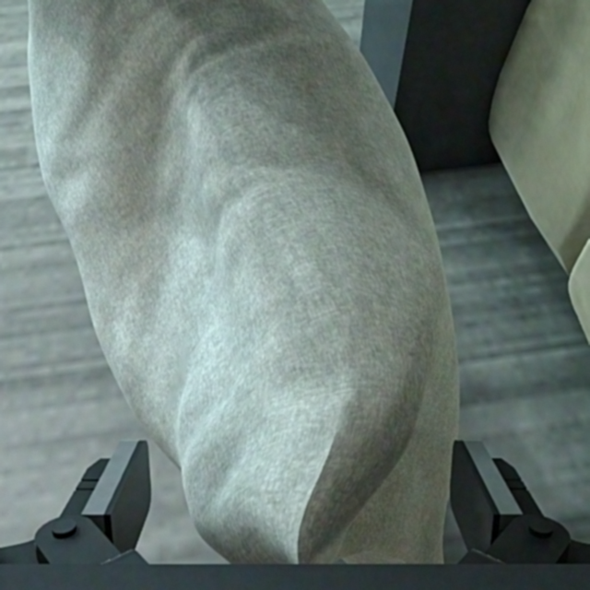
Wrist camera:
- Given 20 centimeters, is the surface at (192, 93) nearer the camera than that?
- No.
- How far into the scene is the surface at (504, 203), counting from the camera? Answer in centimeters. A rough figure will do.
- Roughly 68 centimeters.
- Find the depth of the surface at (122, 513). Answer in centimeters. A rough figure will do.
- 15 centimeters or so.
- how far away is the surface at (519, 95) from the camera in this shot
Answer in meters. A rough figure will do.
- The camera is 0.56 meters from the surface at (519, 95).
